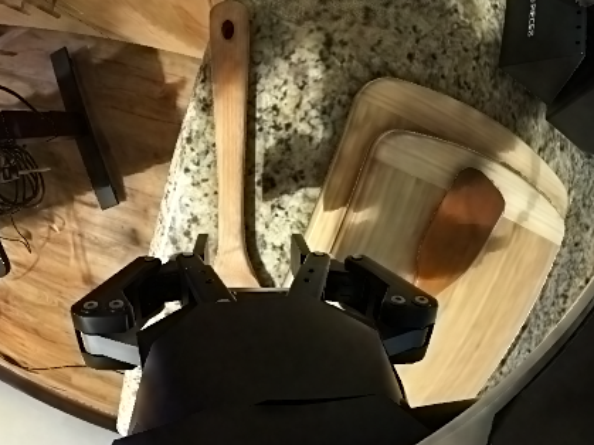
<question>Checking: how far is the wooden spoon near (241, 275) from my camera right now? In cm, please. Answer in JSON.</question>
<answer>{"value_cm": 27.9}</answer>
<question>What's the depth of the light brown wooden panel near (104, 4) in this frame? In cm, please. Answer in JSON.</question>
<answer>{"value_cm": 46.3}</answer>
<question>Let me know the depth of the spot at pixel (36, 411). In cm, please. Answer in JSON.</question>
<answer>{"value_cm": 109.7}</answer>
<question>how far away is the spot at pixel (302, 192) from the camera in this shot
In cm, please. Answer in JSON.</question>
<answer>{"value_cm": 28.4}</answer>
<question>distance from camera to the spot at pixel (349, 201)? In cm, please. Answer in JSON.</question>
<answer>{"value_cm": 27.3}</answer>
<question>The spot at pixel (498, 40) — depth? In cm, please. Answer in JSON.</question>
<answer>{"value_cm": 27.2}</answer>
